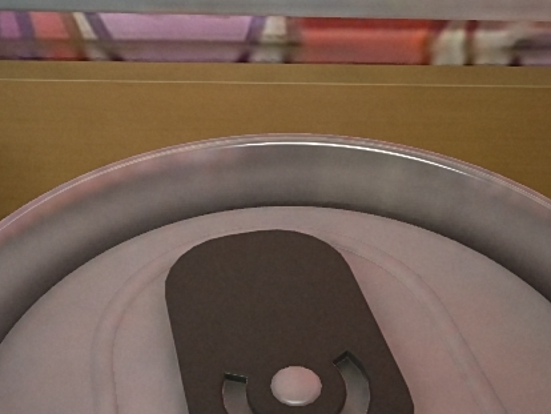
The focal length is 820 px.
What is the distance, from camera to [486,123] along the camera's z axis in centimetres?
23.0

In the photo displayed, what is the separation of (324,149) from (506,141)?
0.17 meters

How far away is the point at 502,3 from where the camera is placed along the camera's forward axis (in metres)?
0.20

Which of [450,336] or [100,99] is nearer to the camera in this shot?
[450,336]

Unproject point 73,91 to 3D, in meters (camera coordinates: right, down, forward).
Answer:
(-0.056, -0.032, 0.227)

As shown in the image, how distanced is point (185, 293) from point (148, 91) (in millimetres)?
172

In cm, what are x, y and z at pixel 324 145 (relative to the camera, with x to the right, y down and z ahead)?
(0.4, -0.5, 7.2)

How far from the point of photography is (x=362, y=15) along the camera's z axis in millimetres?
204

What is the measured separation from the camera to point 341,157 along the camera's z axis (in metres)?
0.07

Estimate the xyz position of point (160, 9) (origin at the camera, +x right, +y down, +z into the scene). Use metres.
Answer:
(-0.029, -0.049, 0.204)

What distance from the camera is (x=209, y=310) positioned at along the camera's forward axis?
0.06 m

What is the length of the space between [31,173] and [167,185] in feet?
0.60

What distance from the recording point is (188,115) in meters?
0.23

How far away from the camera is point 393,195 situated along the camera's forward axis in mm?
73

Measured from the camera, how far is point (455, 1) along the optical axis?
0.660ft

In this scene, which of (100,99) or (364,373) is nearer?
(364,373)

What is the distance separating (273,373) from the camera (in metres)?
0.06

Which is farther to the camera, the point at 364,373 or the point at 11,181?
the point at 11,181

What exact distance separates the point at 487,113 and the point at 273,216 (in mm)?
170
